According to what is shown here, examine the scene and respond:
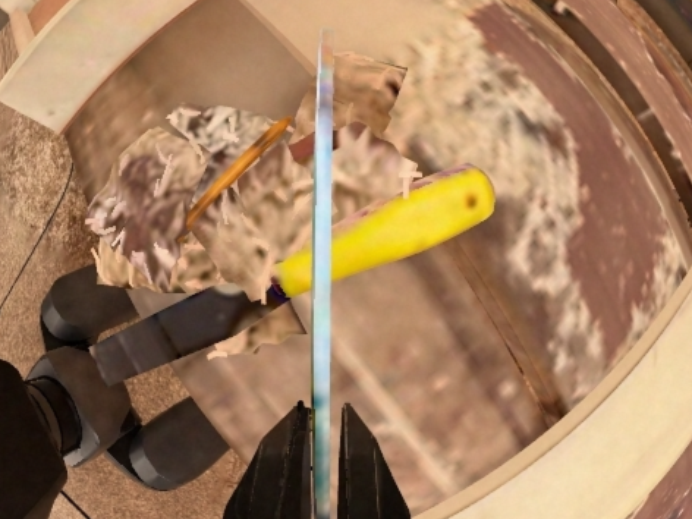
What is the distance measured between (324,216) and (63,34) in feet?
0.781

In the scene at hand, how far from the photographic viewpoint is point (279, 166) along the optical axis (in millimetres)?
158

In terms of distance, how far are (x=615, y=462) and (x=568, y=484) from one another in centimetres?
4.9

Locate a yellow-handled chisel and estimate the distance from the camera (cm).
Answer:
[232,308], 16.1 cm

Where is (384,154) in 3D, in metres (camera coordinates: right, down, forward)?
(0.020, -0.053, 0.157)

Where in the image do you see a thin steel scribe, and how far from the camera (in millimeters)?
(326, 79), 109 millimeters

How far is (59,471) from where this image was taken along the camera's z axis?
0.504 ft

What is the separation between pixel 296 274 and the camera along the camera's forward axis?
0.503ft

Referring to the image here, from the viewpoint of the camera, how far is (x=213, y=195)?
6.52 inches

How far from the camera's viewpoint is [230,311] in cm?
16.1

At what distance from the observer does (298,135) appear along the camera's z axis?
0.564ft

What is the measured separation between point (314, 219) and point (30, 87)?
9.71 inches

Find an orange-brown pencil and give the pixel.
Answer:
(274, 129)

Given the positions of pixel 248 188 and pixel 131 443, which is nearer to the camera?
pixel 248 188

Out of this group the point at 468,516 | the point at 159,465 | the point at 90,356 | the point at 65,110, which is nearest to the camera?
the point at 468,516

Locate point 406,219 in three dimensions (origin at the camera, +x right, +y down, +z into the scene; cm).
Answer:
(2.9, -1.9, 15.0)

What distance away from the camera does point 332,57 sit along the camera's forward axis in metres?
0.114

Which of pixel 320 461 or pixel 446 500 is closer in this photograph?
pixel 320 461

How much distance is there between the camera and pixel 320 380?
85mm
